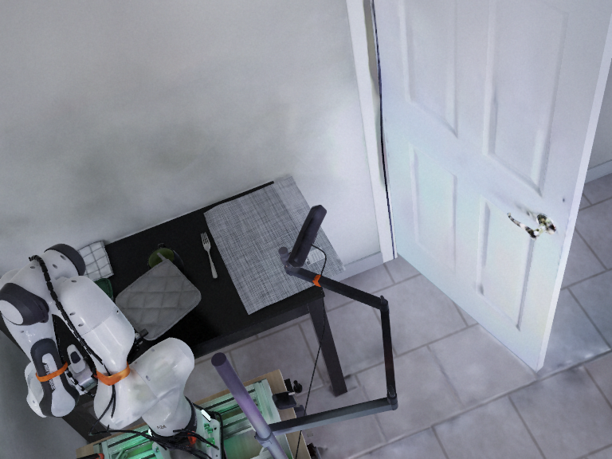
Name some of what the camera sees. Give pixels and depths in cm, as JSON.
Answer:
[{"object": "small grey quilted mat", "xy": [164, 302], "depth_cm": 213.8}]

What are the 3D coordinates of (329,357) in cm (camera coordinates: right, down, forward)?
(8.2, 44.5, 257.0)

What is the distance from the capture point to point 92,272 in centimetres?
241.1

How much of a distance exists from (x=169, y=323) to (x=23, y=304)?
0.570 meters

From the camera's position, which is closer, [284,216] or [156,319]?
[156,319]

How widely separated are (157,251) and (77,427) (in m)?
0.615

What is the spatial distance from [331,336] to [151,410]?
825 millimetres

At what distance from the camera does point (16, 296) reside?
5.183 feet

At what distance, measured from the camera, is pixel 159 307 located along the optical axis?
2.131 meters

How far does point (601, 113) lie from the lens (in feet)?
9.538

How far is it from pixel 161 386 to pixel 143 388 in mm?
42

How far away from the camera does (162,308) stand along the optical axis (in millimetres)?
2128

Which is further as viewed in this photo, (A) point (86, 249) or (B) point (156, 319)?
(A) point (86, 249)

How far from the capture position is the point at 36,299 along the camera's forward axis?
5.211 feet

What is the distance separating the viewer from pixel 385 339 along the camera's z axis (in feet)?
5.453

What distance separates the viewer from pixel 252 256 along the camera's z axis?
92.84 inches

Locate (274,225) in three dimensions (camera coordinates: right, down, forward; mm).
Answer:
(-103, -12, 2416)

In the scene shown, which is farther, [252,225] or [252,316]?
[252,225]
